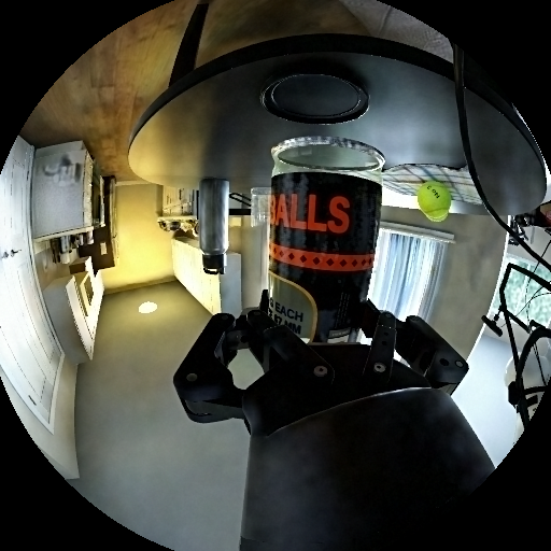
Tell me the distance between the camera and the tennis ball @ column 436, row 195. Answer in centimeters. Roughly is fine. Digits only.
23

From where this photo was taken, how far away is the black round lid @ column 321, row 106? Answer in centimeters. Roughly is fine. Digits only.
12

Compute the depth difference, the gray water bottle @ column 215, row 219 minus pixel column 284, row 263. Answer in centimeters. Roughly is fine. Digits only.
39

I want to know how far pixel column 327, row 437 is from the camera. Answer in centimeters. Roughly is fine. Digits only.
3

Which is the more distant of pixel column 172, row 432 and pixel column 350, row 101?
pixel column 172, row 432

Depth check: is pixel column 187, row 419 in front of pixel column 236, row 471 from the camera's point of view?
no

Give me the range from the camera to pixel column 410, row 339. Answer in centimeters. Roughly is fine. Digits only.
11

